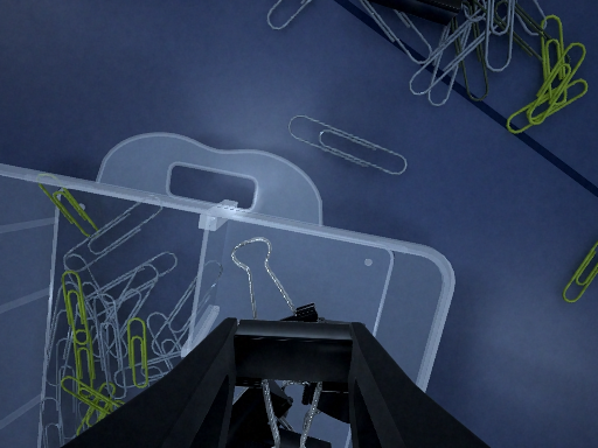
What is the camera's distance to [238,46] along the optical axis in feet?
0.46

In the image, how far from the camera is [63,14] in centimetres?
13.9

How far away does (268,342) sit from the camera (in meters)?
0.10

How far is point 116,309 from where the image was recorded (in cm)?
15.2

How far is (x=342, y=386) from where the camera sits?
0.11m

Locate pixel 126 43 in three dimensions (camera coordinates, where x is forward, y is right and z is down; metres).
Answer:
(0.140, -0.062, -0.065)

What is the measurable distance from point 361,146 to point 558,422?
144 mm

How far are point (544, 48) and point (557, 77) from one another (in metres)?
0.01

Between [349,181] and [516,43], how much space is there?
75 millimetres

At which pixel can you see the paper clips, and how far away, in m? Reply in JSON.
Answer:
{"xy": [116, 324], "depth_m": 0.155}

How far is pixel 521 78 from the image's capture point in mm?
140

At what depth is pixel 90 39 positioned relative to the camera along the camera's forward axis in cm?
14.0

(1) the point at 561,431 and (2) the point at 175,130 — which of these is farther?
(1) the point at 561,431

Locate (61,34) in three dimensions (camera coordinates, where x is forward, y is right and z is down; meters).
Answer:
(0.140, -0.086, -0.068)

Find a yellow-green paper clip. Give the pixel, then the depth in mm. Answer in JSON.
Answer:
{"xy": [144, 364], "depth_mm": 157}

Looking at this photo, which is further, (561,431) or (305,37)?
(561,431)

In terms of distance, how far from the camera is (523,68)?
0.14m

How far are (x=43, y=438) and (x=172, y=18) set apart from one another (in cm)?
17.7
